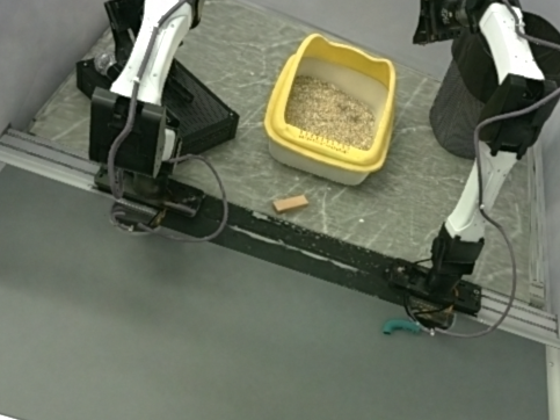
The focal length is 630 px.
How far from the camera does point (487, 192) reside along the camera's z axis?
1.10 metres

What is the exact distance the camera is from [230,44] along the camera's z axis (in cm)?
167.0

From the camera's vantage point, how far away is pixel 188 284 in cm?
116.5

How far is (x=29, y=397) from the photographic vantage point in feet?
3.21

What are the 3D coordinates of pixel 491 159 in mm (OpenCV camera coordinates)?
(370, -89, 1066)

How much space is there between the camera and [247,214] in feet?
4.30

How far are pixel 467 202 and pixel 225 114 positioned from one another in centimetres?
56.7

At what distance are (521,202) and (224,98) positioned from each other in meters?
0.78

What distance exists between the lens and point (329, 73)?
1.60 metres

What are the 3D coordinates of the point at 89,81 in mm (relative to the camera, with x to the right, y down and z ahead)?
(-390, -265, 1389)

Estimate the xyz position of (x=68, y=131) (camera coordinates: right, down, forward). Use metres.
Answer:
(-0.422, -0.156, 1.350)

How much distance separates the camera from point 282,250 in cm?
126.4

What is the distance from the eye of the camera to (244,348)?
1103 millimetres

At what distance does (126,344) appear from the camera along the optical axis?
106.6 cm
